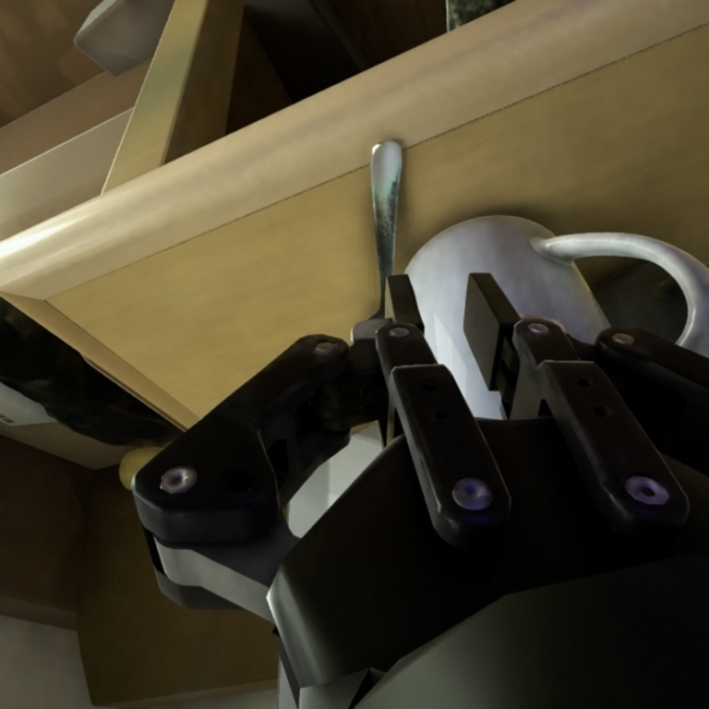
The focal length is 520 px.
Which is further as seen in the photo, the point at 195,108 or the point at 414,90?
the point at 195,108

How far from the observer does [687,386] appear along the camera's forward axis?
108 mm

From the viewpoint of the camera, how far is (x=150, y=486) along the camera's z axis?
83 mm

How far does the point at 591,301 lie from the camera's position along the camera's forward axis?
0.664ft

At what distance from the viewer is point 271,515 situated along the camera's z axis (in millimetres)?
84

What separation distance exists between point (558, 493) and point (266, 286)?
20.1 cm

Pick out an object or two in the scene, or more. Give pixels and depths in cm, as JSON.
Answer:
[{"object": "metal utensil", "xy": [383, 197], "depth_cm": 21.9}]

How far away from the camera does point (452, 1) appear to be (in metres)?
0.453

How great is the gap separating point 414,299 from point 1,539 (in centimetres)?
99.0

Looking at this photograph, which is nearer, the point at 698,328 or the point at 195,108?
the point at 698,328

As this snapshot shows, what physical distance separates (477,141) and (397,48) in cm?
82.4

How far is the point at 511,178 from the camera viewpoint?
22.2cm

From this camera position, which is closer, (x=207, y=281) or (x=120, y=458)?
(x=207, y=281)

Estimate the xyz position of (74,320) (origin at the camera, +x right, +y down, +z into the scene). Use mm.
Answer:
(-145, -17, 269)

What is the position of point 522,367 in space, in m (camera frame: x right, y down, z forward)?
(0.039, 0.003, 0.119)

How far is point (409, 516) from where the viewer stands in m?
0.081

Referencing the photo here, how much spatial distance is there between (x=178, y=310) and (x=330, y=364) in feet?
0.586

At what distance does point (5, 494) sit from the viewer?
893 mm
